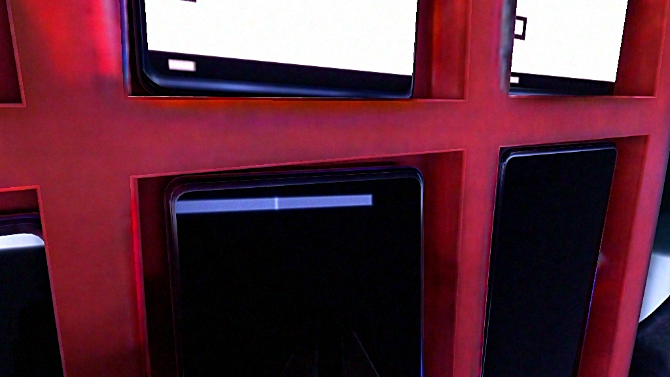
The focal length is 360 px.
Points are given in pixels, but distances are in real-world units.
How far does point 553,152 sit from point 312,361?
0.121 meters

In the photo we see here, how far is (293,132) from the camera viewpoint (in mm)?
90

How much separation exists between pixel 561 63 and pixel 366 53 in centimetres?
8.9

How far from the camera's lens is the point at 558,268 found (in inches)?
6.34

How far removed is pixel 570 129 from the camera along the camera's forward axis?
137mm

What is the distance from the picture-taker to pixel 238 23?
0.087 metres

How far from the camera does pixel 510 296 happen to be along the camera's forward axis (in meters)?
0.149

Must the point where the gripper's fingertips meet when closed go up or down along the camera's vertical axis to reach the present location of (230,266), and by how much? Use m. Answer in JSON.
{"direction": "up", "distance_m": 0.026}

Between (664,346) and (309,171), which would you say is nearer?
(309,171)

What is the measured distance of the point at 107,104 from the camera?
7.2 centimetres

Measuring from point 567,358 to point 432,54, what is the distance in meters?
0.165

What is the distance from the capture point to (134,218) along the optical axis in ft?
0.253

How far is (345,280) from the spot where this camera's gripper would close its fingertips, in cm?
1.9

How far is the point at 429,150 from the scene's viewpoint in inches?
4.30

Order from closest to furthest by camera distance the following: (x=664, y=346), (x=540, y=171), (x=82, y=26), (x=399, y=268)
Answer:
(x=82, y=26), (x=399, y=268), (x=540, y=171), (x=664, y=346)

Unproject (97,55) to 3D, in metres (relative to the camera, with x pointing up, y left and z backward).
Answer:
(0.026, 0.046, -0.070)

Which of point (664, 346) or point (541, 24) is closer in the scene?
point (541, 24)

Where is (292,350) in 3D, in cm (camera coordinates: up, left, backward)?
(-4.7, 1.2, -10.4)

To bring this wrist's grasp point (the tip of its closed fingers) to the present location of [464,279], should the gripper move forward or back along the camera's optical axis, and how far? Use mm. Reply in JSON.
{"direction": "forward", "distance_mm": 20}

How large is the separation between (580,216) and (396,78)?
11.3 cm

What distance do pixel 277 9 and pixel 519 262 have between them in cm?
12.9

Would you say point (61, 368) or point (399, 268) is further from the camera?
point (399, 268)

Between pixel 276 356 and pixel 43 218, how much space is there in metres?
0.066

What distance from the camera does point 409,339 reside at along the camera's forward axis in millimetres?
121

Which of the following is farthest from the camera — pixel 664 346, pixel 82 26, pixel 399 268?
pixel 664 346

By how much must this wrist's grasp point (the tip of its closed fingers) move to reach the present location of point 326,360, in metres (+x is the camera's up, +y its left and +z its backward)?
(-0.006, 0.001, -0.004)

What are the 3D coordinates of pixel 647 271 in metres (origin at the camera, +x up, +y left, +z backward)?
(-0.042, -0.158, -0.184)
